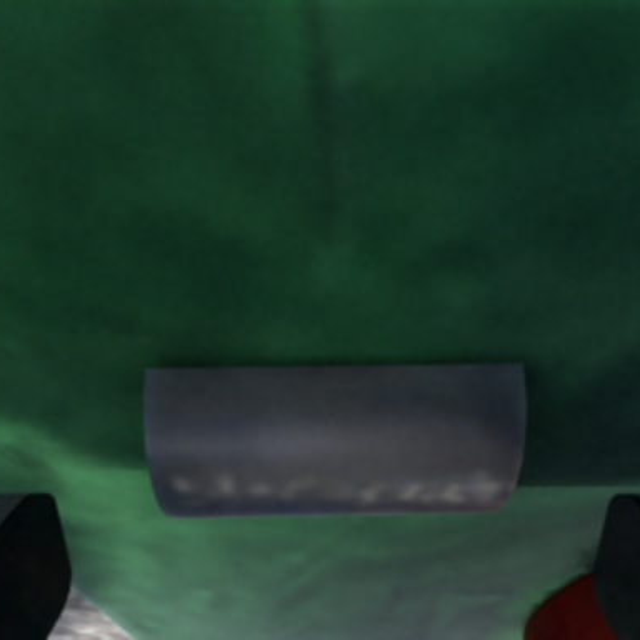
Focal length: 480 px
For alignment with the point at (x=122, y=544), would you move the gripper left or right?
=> Left.
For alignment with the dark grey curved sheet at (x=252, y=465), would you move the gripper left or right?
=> Left.
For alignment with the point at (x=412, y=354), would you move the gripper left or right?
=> Right.
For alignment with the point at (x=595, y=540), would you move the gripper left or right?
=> Right.
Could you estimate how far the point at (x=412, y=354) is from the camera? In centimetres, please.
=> Roughly 8.5cm.
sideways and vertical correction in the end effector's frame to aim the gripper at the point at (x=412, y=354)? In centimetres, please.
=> Right by 1.5cm, up by 2.4cm.
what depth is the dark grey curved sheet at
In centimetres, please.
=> Roughly 8.5cm.
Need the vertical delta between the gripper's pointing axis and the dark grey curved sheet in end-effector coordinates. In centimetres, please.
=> Up by 0.5cm.
